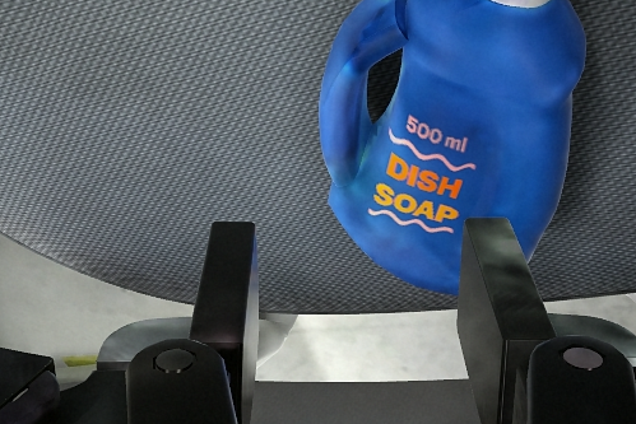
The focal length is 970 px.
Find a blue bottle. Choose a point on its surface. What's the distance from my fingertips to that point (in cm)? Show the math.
Where the fingertips would meet: pixel (358, 274), depth ≈ 16.3 cm
Blue bottle: pixel (492, 121), depth ≈ 25.1 cm
Ahead = object depth - fingertip depth = 25.1 - 16.3 = 8.8 cm
Right of the fingertips ≈ 4.0 cm
Down from the fingertips ≈ -3.4 cm
Total distance = √(ahead² + right² + down²) = √(8.8² + 4.0² + (-3.4)²) = 10.2 cm
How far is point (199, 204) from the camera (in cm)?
35.2
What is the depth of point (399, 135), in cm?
26.7
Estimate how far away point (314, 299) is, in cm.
38.6
